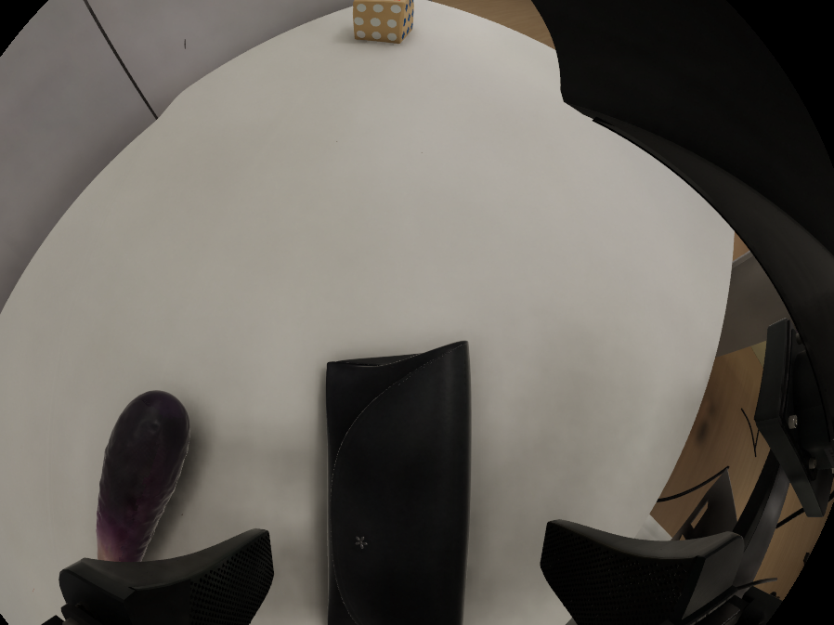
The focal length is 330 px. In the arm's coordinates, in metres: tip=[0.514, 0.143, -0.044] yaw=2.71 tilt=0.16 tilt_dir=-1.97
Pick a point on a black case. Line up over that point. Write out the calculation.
Black case: pixel (383, 574)
Going straight down, the gripper lands at: (408, 539)
Error right in the picture: about -0.010 m
Error up in the picture: about -0.018 m
Picture right, in the arm's axes = (cos(yaw), sin(yaw)) = (cos(2.71), sin(2.71)) = (-0.908, 0.418)
Picture up, in the arm's axes = (-sin(yaw), cos(yaw)) = (-0.418, -0.908)
Move = error right * picture right + error up * picture up = -0.010 * (-0.908, 0.418) + (-0.018) * (-0.418, -0.908) = (0.017, 0.012) m
New position = tip + move = (0.514, 0.143) + (0.017, 0.012) = (0.531, 0.155) m
Distance to move = sqrt(0.017^2 + 0.012^2) = 0.021 m
Lined up before the move (within 0.02 m)? 0.021 >= 0.02, so no
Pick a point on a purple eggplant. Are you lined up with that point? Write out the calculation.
Purple eggplant: pixel (132, 516)
Going straight down, the gripper lands at: (408, 539)
Error right in the picture: about -0.142 m
Error up in the picture: about -0.012 m, after correcting for the viewing angle (in raw pixels, the point is above the landing spot)
Picture right, in the arm's axes = (cos(yaw), sin(yaw)) = (cos(2.71), sin(2.71)) = (-0.908, 0.418)
Picture up, in the arm's axes = (-sin(yaw), cos(yaw)) = (-0.418, -0.908)
Move = error right * picture right + error up * picture up = -0.142 * (-0.908, 0.418) + (-0.012) * (-0.418, -0.908) = (0.134, -0.048) m
New position = tip + move = (0.514, 0.143) + (0.134, -0.048) = (0.648, 0.095) m
Distance to move = sqrt(0.134^2 + (-0.048)^2) = 0.142 m
Lined up (within 0.02 m)? 0.142 >= 0.02, so no
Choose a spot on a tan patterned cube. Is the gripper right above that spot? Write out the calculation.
Tan patterned cube: pixel (369, 20)
Going straight down, the gripper lands at: (408, 539)
Error right in the picture: about -0.027 m
Error up in the picture: about 0.448 m
Picture right, in the arm's axes = (cos(yaw), sin(yaw)) = (cos(2.71), sin(2.71)) = (-0.908, 0.418)
Picture up, in the arm's axes = (-sin(yaw), cos(yaw)) = (-0.418, -0.908)
Move = error right * picture right + error up * picture up = -0.027 * (-0.908, 0.418) + 0.448 * (-0.418, -0.908) = (-0.163, -0.418) m
New position = tip + move = (0.514, 0.143) + (-0.163, -0.418) = (0.351, -0.275) m
Distance to move = sqrt((-0.163)^2 + (-0.418)^2) = 0.449 m
Lined up (within 0.02 m)? 0.449 >= 0.02, so no
